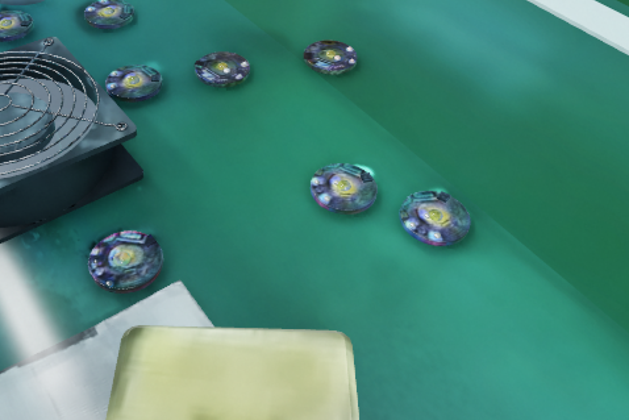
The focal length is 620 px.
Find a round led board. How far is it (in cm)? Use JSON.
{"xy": [423, 207], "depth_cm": 36.7}
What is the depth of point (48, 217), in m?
0.360
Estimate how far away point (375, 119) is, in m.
0.429
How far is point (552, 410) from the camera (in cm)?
28.9
